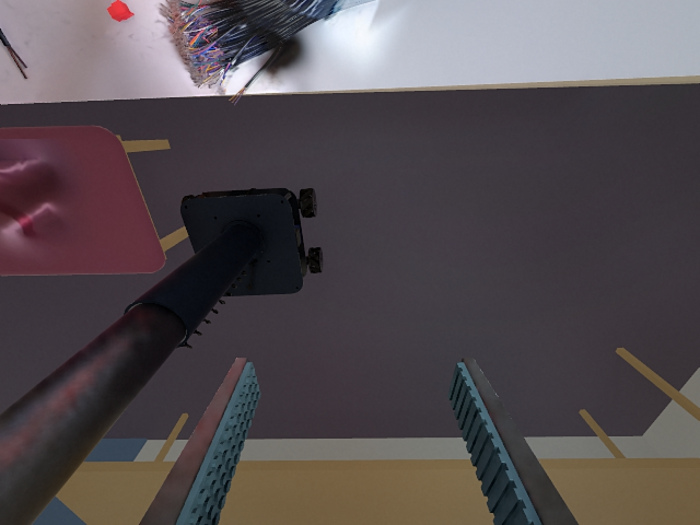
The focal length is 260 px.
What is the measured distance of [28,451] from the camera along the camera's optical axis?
348mm

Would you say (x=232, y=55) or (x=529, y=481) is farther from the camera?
(x=232, y=55)

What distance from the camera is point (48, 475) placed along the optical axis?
35.5 centimetres

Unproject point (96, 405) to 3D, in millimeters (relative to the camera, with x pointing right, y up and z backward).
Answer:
(-421, -237, -427)

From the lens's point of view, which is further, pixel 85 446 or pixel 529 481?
pixel 85 446

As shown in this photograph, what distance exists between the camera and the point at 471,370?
0.104 metres

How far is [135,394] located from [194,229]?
79.4 centimetres

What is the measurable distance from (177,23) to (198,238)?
854 mm

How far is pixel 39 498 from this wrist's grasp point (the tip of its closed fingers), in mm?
544

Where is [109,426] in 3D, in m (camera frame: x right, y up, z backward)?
(-0.421, -0.287, -0.451)

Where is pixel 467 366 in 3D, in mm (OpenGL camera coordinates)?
(48, -43, -106)

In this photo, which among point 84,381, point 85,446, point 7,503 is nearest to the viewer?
point 7,503

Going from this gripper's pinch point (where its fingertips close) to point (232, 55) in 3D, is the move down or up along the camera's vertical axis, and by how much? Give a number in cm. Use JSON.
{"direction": "up", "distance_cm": 42.2}

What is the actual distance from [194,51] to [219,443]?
615 millimetres

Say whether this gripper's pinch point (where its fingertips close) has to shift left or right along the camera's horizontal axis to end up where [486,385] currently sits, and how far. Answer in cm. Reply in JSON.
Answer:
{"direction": "right", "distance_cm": 5.0}

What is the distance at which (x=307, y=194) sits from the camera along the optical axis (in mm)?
1202

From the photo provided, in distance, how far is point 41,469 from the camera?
1.145 feet

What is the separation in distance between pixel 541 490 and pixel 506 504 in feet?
0.037

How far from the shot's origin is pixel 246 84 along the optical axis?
49.8 cm

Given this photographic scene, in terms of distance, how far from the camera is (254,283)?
125.7 cm

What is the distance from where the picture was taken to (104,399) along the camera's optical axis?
43.9cm

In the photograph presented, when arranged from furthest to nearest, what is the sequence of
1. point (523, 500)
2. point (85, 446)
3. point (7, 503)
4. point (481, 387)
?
point (85, 446)
point (7, 503)
point (481, 387)
point (523, 500)

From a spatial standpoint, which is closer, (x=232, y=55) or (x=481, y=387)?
(x=481, y=387)

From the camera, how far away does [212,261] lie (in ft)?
2.686

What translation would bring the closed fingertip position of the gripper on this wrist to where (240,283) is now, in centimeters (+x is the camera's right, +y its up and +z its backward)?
(-54.0, -5.9, -113.0)

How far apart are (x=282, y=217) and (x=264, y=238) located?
0.455ft

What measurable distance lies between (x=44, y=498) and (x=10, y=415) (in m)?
0.126
